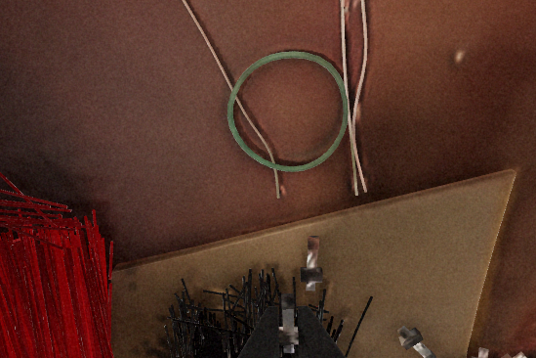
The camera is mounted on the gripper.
Seen from the hand camera, aiming at the green rubber band near <334, 70> calls for a shift up.
To reach the green rubber band near <334, 70>, the hand has to go right.
